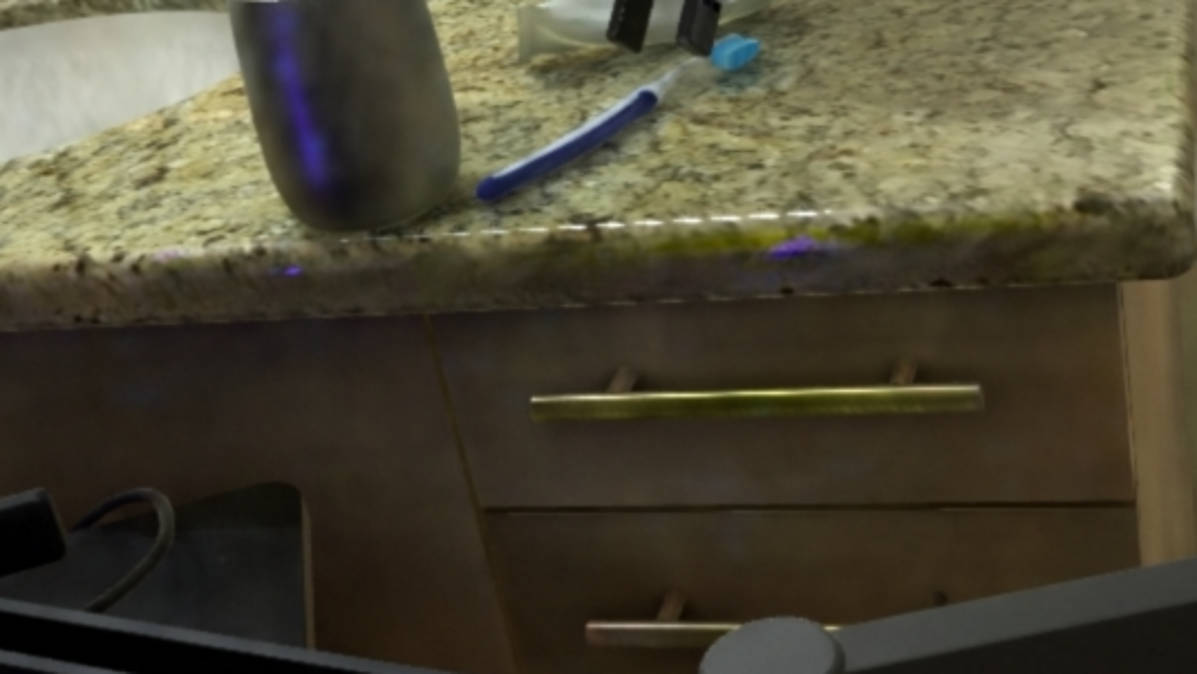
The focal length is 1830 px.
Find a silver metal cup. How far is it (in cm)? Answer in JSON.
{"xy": [334, 133], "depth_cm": 75.9}
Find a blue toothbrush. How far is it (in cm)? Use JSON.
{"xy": [734, 48], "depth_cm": 89.2}
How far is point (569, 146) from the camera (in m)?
0.819
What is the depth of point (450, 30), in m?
1.043
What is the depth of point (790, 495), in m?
0.824
